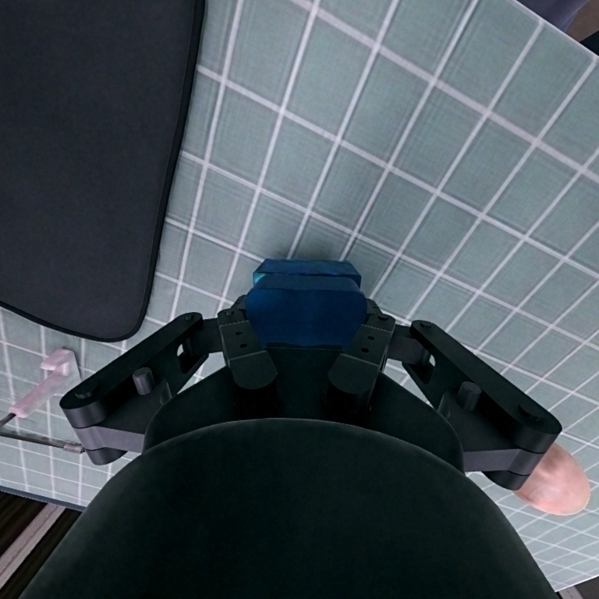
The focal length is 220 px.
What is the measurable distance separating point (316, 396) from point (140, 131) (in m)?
0.19

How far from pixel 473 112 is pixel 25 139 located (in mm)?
288

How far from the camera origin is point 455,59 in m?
0.12

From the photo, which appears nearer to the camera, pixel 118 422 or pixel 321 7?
pixel 118 422

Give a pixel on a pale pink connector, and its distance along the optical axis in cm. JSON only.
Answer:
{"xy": [64, 363], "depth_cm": 21.5}

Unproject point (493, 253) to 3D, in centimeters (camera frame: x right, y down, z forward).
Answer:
(14.7, -3.5, 16.4)

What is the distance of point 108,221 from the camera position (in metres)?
0.16

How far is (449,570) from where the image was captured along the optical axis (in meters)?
0.02

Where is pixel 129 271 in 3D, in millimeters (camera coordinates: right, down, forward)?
(-140, -23, 178)

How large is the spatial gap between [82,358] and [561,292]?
44.3 cm

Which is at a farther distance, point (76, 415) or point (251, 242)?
point (251, 242)

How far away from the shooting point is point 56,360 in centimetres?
20.7

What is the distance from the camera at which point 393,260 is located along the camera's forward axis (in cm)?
17.0

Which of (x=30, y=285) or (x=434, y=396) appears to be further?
(x=30, y=285)

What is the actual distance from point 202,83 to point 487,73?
16.8 cm

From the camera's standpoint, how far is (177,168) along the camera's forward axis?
0.495ft

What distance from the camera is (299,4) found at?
4.61 inches

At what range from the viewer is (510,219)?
0.15 meters
